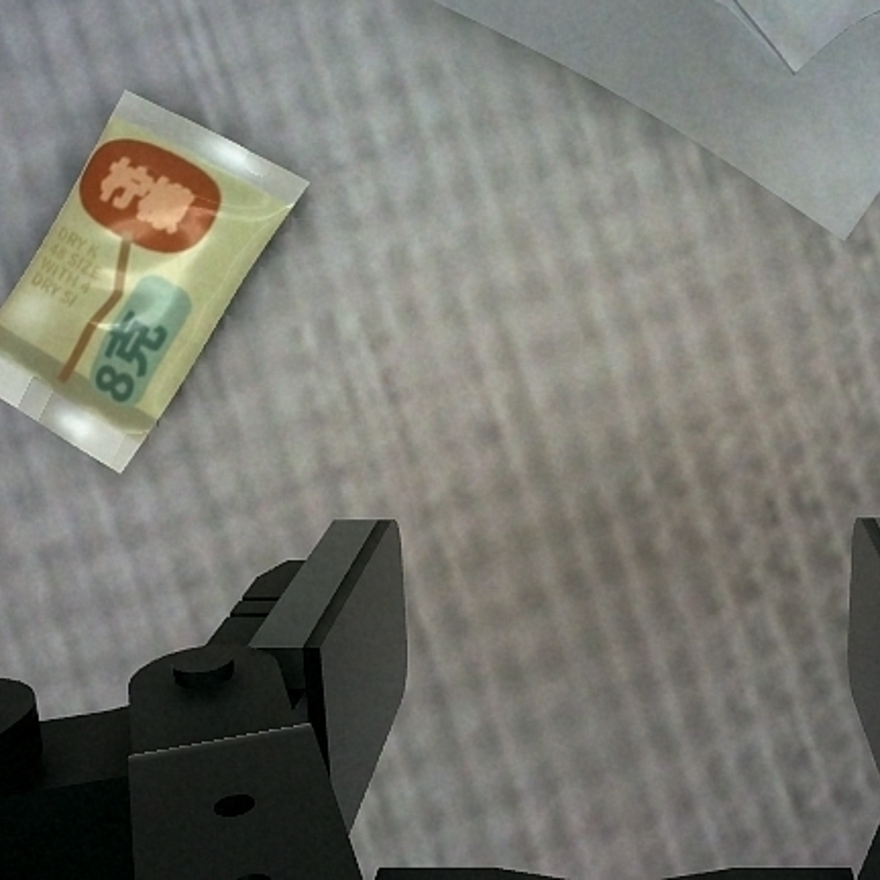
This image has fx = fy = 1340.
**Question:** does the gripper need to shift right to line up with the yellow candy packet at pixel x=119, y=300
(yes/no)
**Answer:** No.

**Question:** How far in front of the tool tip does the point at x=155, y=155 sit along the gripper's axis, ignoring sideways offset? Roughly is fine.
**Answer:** 4 in.

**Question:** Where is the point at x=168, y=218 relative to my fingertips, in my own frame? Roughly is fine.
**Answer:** Left by 3 in, up by 1 in and forward by 4 in.

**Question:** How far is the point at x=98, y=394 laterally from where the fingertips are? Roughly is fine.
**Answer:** Left by 4 in.

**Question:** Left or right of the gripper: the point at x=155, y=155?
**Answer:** Left.

